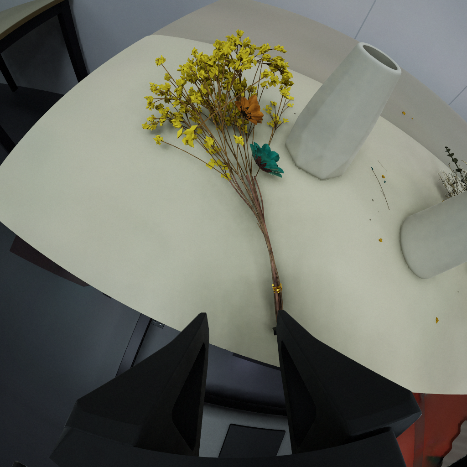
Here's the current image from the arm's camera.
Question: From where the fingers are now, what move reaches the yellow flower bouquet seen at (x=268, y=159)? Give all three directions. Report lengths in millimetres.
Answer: I can touch the yellow flower bouquet seen at (x=268, y=159) with my fingertips by moving 22 mm to the right, 66 mm up and 104 mm forward.

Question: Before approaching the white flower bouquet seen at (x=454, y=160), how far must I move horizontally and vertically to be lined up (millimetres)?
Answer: The gripper is lined up with the white flower bouquet seen at (x=454, y=160) once it moves 328 mm to the right and 93 mm up.

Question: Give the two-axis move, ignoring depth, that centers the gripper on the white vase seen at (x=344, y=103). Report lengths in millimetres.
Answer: To aim the arm at the white vase seen at (x=344, y=103), jog it 83 mm to the right and 117 mm up.

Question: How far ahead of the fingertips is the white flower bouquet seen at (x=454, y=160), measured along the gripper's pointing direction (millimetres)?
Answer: The forward offset of the white flower bouquet seen at (x=454, y=160) from the gripper's fingertips along the tool axis is 183 mm.

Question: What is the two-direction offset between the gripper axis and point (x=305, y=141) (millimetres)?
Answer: Aligning the claw with point (x=305, y=141) in the end effector's frame takes 62 mm to the right and 83 mm up.

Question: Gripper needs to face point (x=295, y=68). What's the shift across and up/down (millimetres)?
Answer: For the TCP to aim directly at point (x=295, y=68), the required in-plane correction is 92 mm to the right and 209 mm up.

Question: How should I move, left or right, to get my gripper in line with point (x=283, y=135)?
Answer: To reach point (x=283, y=135), the hand has to go right.

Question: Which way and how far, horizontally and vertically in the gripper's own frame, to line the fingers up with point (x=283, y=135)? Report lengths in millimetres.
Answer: The sideways and vertical offset from the gripper's axis to point (x=283, y=135) is 49 mm to the right and 88 mm up.

